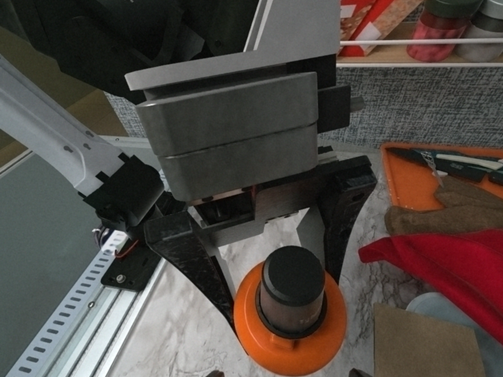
Query: If you want to line up with the point at column 362, row 279, is it a left or a right move?
[A] left
[B] right
Result: [B]
Query: In the wrist view, how should the gripper be shifted to sit in line with the red jar at column 437, row 29?
[A] 21.1 centimeters to the left, then 21.3 centimeters down
[B] 21.1 centimeters to the right, then 21.3 centimeters down
[C] 21.1 centimeters to the left, then 21.3 centimeters up
[D] 21.1 centimeters to the right, then 21.3 centimeters up
Result: [D]
Query: How far the fingers are from the red cloth at column 490, row 255?
[A] 98.9 centimeters
[B] 54.1 centimeters
[C] 29.5 centimeters
Result: [C]
Query: How far forward, along the gripper's axis, is the point at column 120, row 2 from the tips of the jaws?
[A] 2.5 centimeters
[B] 1.3 centimeters
[C] 4.8 centimeters
[D] 9.3 centimeters
Result: [D]
Query: I need to point straight at the point at column 120, row 2. How much left/right, how much up/down?
[A] 9.2 centimeters to the right, then 16.2 centimeters up
[B] 9.2 centimeters to the left, then 16.2 centimeters down
[C] 9.2 centimeters to the right, then 16.2 centimeters down
[D] 9.2 centimeters to the left, then 16.2 centimeters up
Result: [D]
Query: how much further does the gripper need to advance to be level with the red jar at column 437, row 29
[A] 27.8 centimeters
[B] 40.7 centimeters
[C] 59.6 centimeters
Result: [A]
